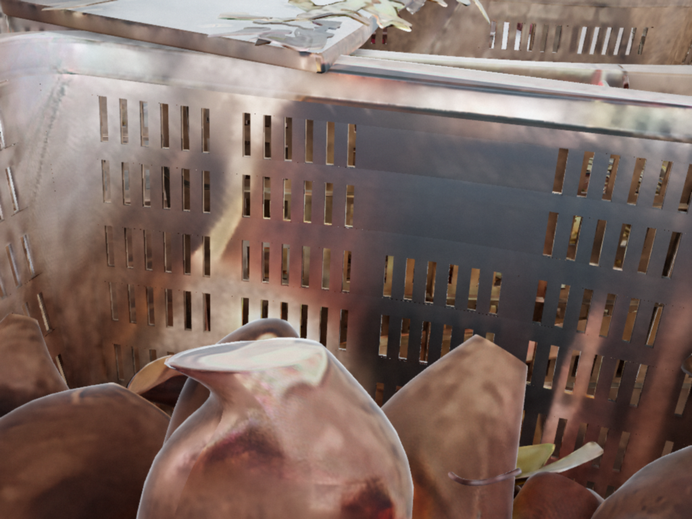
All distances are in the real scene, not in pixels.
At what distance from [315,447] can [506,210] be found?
0.717 ft

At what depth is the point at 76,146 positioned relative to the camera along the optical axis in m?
0.444

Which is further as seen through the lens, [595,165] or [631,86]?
[631,86]

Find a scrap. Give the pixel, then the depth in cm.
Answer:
[531, 458], 39.3 cm

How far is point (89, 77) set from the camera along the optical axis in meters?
0.426

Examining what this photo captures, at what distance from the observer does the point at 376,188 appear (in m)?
0.414

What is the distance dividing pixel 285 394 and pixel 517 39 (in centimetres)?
181.8

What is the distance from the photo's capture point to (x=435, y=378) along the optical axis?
34.8 cm

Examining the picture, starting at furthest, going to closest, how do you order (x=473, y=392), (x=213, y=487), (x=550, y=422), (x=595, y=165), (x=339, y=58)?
1. (x=550, y=422)
2. (x=339, y=58)
3. (x=595, y=165)
4. (x=473, y=392)
5. (x=213, y=487)

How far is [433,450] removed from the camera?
0.317 meters

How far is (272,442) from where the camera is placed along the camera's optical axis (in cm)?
22.1

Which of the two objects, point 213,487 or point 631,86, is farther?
point 631,86

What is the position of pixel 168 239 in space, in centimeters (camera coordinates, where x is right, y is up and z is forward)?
(-19.2, 2.2, 79.9)

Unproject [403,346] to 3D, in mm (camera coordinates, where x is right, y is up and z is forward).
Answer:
(45, -68, 576)

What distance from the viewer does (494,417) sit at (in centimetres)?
33.4

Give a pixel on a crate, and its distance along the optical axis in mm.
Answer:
(418,158), 401 mm

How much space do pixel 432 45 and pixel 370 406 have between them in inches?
23.50

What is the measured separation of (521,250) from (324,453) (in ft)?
0.725

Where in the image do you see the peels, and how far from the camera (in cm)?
(313, 12), 45.6 cm

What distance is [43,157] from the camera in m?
0.439
